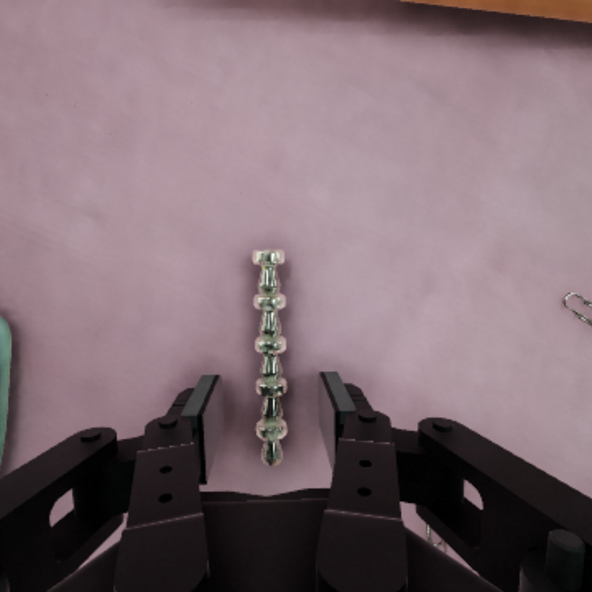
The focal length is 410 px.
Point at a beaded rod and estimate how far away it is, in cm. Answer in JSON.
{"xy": [268, 342], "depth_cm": 14.6}
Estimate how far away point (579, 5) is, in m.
0.131
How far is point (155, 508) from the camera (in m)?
0.069
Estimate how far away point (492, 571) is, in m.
0.085
